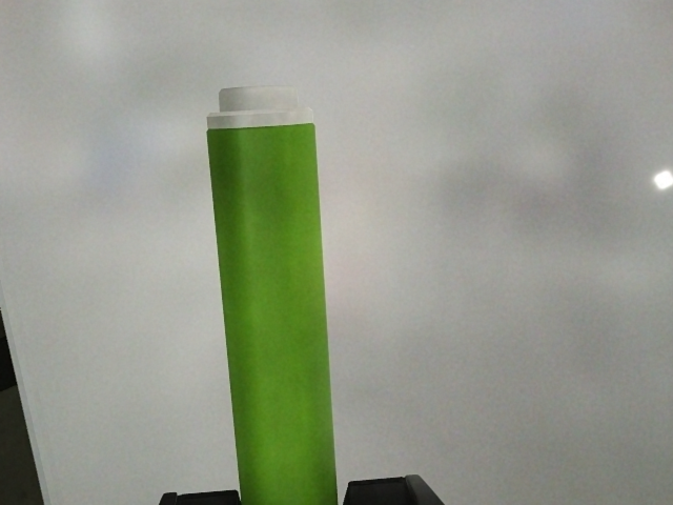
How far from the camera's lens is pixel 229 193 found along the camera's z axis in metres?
0.090

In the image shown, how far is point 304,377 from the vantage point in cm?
9.5

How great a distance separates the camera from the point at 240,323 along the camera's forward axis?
9.3cm

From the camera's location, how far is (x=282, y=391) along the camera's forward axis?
9.4 cm

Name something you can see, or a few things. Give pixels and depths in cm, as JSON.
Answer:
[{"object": "green marker pen", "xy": [260, 259], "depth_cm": 9.1}]

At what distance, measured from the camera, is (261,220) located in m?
0.089

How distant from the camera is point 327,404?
0.100 meters

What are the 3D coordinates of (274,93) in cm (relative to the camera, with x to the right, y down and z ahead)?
(-0.8, -2.1, 8.9)

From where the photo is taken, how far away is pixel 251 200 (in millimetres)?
89

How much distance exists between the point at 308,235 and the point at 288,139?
13 millimetres

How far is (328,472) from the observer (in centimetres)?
10.1

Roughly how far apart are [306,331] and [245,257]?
0.013 meters

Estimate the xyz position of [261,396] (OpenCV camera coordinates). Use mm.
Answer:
(-10, 20, 95)

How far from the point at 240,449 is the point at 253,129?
4.6 centimetres
